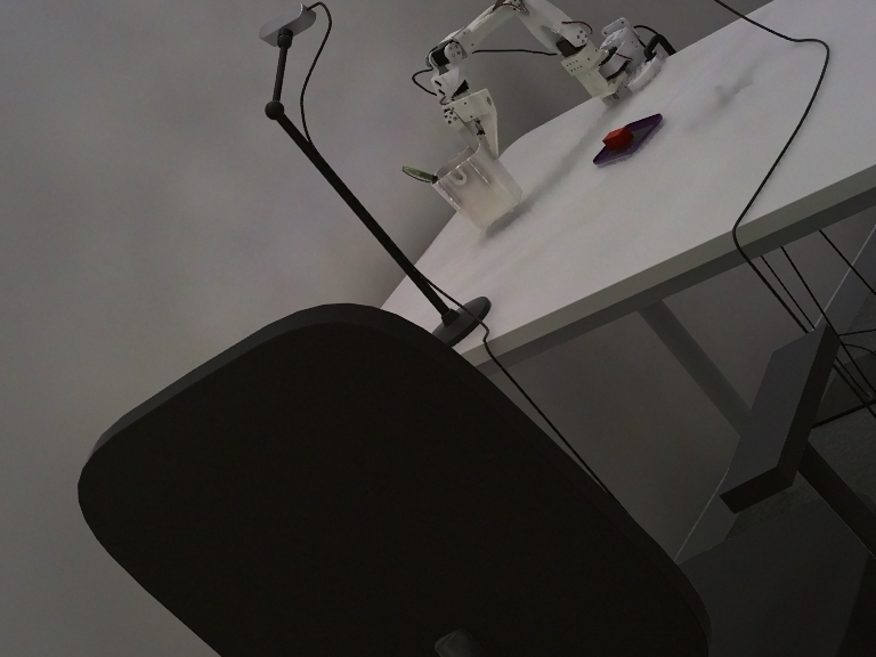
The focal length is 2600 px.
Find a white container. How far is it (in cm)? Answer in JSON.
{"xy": [496, 194], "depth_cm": 372.8}
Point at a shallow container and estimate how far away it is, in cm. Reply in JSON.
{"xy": [651, 123], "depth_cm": 364.2}
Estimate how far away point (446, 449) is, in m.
2.356
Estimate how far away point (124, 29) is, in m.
3.772
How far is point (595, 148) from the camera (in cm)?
375.2
